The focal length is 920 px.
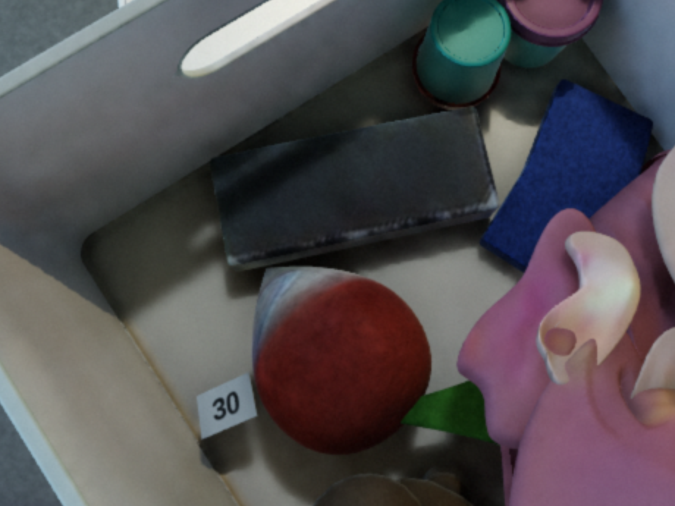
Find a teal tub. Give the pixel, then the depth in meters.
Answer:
(461,38), 0.394 meters

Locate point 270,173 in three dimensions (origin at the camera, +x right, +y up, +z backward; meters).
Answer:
(-0.030, 0.036, -0.415)

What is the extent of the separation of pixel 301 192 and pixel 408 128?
57 millimetres

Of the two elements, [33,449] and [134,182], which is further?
[134,182]

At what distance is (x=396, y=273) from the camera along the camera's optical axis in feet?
1.43

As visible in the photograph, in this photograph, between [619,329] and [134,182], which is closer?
[619,329]

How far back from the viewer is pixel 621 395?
0.33 meters

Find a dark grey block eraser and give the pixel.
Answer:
(374, 192)

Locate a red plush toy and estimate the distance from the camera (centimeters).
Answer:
(338, 355), 35.8 centimeters

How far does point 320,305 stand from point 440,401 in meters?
0.06

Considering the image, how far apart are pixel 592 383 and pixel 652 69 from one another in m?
0.17

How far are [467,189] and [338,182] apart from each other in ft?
0.19

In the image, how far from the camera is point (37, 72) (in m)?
0.29

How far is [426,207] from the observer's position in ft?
1.35

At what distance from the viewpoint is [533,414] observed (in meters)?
0.32

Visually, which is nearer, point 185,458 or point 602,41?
point 185,458

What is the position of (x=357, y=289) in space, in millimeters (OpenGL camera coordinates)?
(8, -15, -376)

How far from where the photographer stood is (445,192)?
414mm

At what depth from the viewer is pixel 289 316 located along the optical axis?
0.37 meters

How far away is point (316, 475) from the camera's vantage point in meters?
0.42
